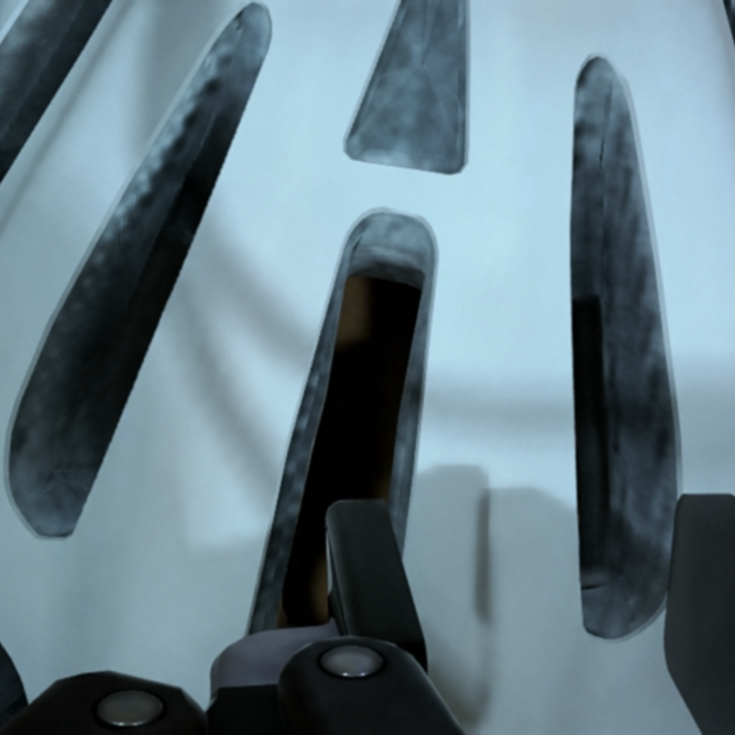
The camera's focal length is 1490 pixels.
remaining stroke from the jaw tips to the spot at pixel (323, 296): 43 mm.
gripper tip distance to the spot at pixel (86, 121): 89 mm.
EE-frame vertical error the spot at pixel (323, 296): Up: 22 mm.
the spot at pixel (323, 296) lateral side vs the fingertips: Left.
